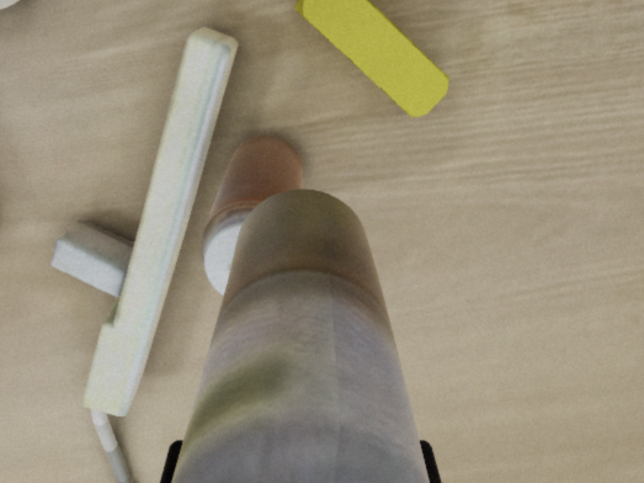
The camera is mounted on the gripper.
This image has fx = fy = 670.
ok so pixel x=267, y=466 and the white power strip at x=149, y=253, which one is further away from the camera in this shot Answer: white power strip at x=149, y=253
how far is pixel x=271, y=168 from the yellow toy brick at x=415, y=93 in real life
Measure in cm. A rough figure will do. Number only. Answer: 9
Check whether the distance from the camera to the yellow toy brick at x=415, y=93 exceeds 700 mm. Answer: No
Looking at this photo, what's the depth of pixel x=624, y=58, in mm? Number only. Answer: 424
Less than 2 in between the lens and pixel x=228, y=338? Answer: No
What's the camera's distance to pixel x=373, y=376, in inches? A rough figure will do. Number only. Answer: 5
